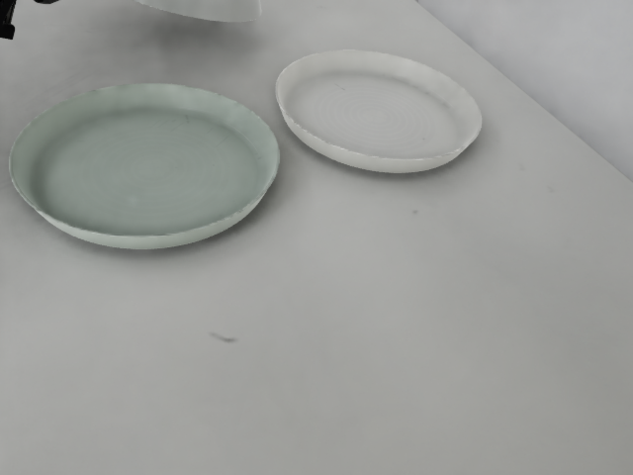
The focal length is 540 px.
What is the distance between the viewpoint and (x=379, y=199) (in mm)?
416

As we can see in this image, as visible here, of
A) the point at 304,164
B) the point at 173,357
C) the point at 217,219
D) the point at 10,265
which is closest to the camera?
the point at 173,357

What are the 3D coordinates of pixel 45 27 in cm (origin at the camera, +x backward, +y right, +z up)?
(-55.0, -27.5, 21.3)

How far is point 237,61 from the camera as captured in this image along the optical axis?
0.547 metres

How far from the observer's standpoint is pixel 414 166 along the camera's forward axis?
43.0 cm

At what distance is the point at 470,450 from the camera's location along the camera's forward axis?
0.278 m

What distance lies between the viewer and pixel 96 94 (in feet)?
1.431

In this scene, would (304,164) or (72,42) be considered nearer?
(304,164)

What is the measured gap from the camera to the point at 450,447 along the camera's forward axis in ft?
0.913

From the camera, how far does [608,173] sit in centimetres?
48.1

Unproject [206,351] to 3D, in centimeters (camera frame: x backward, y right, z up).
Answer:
(-30.1, -6.1, -6.4)

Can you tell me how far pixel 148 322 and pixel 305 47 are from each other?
1.269 ft

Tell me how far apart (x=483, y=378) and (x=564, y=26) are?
37.6cm

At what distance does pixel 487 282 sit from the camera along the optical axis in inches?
14.43

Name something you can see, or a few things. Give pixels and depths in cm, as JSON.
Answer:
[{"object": "white round dish", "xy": [326, 104], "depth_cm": 50.0}, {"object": "green round dish", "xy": [130, 134], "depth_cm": 43.1}]

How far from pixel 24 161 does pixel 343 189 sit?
0.229 meters

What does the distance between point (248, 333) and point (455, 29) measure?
514 mm

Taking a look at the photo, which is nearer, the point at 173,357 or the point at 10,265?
the point at 173,357
